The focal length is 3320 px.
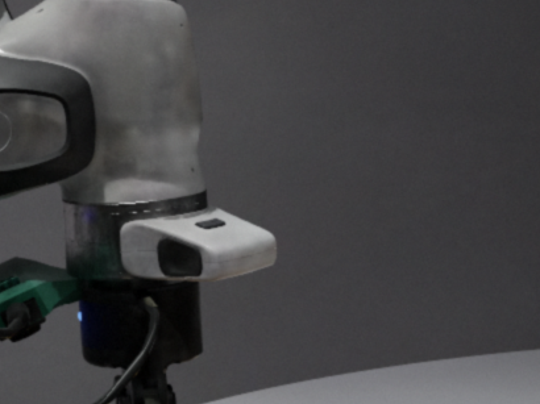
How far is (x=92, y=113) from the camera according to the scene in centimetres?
198.2

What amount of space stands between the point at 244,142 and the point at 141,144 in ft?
3.974

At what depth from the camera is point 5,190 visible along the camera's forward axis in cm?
198.3

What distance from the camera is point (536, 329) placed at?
10.964ft

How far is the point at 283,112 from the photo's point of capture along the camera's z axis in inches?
126.41

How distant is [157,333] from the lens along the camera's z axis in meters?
1.944

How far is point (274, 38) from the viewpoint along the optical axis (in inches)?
125.91

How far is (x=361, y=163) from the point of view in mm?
3248

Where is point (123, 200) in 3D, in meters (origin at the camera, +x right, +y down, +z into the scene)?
(-0.088, -0.001, 1.991)

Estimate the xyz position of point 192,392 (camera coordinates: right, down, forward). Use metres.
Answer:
(-0.074, 0.185, 3.210)

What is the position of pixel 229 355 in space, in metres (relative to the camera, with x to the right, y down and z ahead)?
(-0.039, 0.149, 3.220)

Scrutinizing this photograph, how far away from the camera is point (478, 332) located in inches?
130.63

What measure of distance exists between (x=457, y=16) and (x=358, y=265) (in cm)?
26.3

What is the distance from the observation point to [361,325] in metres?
3.269
